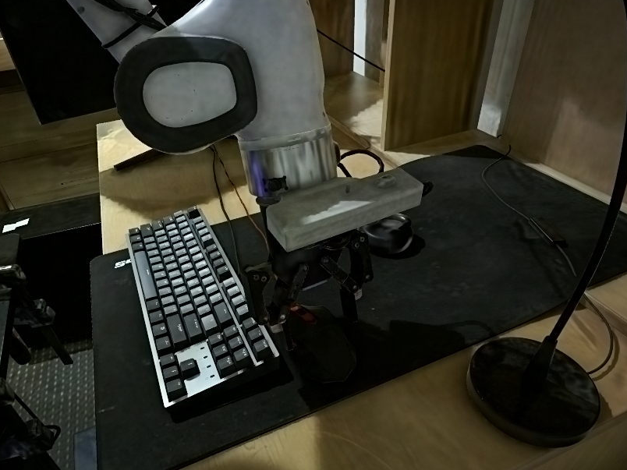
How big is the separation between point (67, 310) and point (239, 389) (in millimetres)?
1274

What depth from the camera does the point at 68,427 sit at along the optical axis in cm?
122.9

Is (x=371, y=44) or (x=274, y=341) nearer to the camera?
(x=274, y=341)

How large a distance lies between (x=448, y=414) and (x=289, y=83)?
355 millimetres

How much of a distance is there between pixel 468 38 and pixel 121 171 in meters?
0.776

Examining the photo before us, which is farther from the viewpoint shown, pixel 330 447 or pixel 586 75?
pixel 586 75

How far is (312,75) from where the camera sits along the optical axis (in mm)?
356

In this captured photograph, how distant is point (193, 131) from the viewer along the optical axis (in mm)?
329

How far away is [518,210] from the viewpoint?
27.04 inches

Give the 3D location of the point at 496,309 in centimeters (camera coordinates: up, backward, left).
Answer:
(-9.5, -54.3, -23.2)

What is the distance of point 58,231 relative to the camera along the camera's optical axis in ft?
4.218

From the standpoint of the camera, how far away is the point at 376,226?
2.147ft

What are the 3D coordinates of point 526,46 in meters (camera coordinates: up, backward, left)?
(0.342, -0.798, -0.384)

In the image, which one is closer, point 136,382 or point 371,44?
point 136,382

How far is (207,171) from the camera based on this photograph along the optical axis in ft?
2.998

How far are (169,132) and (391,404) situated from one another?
343mm

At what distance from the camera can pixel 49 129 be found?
73.47 inches
